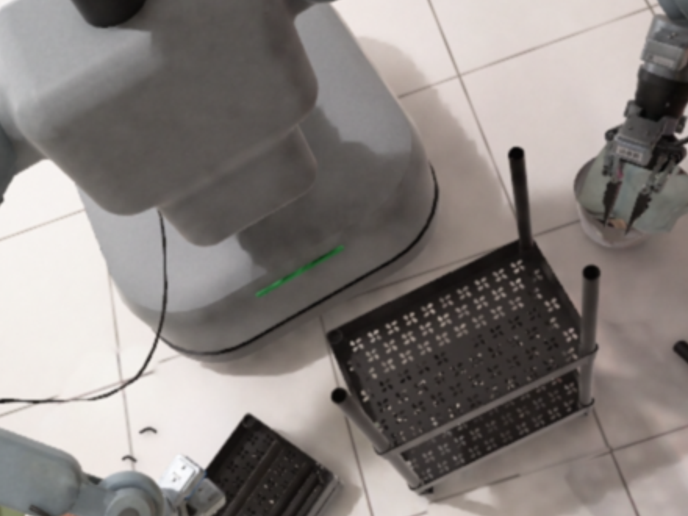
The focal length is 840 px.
### Compute the depth of the black pole at (358,422) in camera coordinates.
A. 1.87 meters
B. 0.95 meters
B. 0.95 meters

### Looking at this photo, what's the depth of the surface at (361,63)?
A. 0.15 meters
B. 0.67 meters
C. 1.45 meters
D. 0.31 meters
C. 1.45 meters

### Guess how far the surface at (463,454) is from the lens.
A. 2.29 meters
B. 0.79 meters
C. 1.34 meters
D. 3.90 meters
C. 1.34 meters

### Please compare the surface at (648,196) and the surface at (324,121) and say which is nearer to the camera.
A. the surface at (324,121)
B. the surface at (648,196)
B. the surface at (648,196)

### What's the depth to the surface at (250,437)?
A. 1.47 meters
B. 0.69 meters
C. 3.14 meters
D. 6.69 meters
A. 1.47 meters

### The surface at (584,285) is how far from the camera?
A. 1.82 meters
B. 0.44 meters
C. 3.72 meters
D. 0.90 meters
D. 0.90 meters

